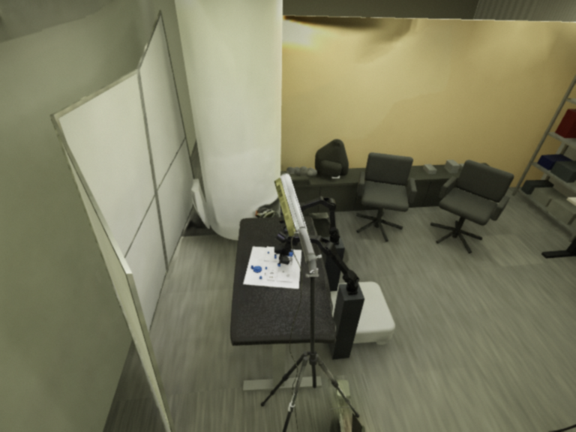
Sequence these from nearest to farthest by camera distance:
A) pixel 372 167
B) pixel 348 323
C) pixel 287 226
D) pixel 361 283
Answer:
1. pixel 287 226
2. pixel 348 323
3. pixel 361 283
4. pixel 372 167

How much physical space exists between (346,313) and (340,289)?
0.170 metres

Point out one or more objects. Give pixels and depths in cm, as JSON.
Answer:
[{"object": "swivel chair", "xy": [394, 193], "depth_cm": 361.4}, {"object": "white task board", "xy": [290, 277], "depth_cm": 224.0}, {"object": "light stand", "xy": [300, 219], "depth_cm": 161.5}]

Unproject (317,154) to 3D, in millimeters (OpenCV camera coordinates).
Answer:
(358, -748, 3867)

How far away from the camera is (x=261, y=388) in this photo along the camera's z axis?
2346 mm

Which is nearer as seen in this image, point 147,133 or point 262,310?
point 262,310

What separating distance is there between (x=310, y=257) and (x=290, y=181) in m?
0.472

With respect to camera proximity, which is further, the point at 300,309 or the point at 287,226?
the point at 300,309

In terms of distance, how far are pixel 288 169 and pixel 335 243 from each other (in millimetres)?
1667

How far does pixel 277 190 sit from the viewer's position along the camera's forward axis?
177.4 cm

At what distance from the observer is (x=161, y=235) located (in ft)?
9.695

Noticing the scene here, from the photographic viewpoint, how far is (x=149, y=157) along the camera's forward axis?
2498mm

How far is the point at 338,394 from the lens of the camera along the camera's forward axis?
232.2 centimetres

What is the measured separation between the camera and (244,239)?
257.4 cm

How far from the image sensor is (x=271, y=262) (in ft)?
7.773

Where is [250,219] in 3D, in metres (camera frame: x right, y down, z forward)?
(-0.329, 0.029, 2.782)

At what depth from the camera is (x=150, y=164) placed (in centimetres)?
253.5

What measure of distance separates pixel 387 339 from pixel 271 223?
134.2 cm
